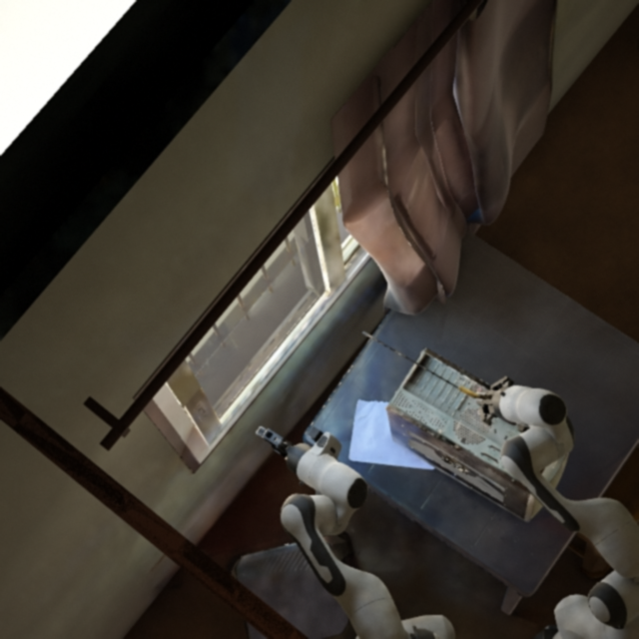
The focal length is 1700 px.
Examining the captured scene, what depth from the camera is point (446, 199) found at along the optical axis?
4.502 metres

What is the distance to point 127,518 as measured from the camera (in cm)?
266.8

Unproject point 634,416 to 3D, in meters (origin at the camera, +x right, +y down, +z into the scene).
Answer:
(0.874, 0.270, 4.716)

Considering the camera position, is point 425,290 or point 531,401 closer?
point 531,401

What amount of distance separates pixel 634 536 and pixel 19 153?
72.77 inches

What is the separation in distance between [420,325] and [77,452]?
2.223 m

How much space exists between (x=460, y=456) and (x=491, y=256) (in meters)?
0.769

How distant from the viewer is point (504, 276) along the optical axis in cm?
483.0

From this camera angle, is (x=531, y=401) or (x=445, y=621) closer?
(x=531, y=401)

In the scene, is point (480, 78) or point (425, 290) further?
point (425, 290)

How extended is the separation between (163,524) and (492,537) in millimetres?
2137

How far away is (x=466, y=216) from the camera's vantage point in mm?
4704

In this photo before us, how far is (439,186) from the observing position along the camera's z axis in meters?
4.409

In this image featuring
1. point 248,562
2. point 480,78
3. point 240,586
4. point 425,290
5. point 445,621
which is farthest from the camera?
point 248,562

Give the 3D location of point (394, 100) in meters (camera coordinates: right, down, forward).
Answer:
(0.154, -0.448, 3.476)

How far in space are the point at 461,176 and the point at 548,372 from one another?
63.4 centimetres

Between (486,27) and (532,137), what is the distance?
1.580 m

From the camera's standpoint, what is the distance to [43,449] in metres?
2.687

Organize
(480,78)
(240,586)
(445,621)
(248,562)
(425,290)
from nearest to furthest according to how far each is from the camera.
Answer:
(240,586) < (480,78) < (445,621) < (425,290) < (248,562)

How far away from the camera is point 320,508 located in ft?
13.031

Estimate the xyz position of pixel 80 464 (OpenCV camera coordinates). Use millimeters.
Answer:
(-377, 229, 2678)

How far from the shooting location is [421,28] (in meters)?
3.563

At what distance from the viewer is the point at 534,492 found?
3.942 m
